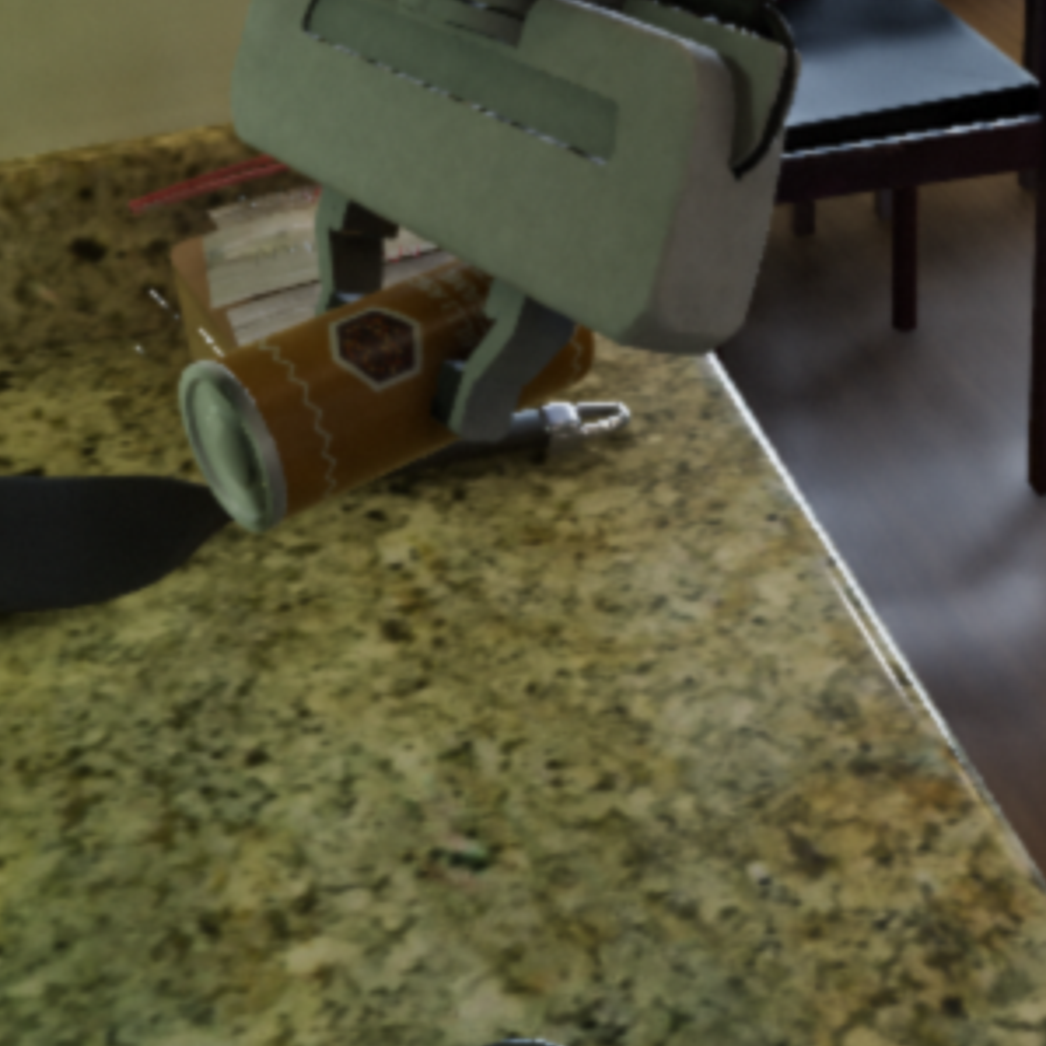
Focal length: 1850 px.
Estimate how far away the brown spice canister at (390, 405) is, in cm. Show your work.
Actual size ≈ 4.8 cm
Edges: (347, 304), (415, 461)
Size in pixels = √((415 − 347)² + (461 − 304)²) = 171 px
Distance from the camera = focal length × actual size ÷ size in pixels = 1850 × 4.8 ÷ 171 = 51.9 cm
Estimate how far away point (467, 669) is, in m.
0.71
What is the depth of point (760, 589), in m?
0.74
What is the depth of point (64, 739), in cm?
69.3
